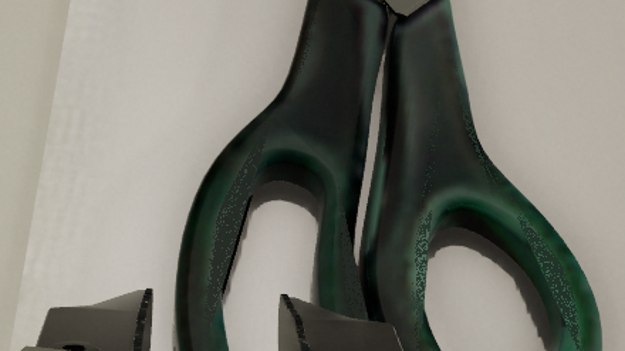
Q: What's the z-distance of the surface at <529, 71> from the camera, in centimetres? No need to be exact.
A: Roughly 30 cm.
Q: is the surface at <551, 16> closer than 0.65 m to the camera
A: yep
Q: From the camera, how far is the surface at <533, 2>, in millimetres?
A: I'd say 310 mm.
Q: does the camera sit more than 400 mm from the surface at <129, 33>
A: nope
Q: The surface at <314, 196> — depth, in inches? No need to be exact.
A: The surface at <314, 196> sits about 11 in away.
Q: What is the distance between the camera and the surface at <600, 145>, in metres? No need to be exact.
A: Looks like 0.30 m.
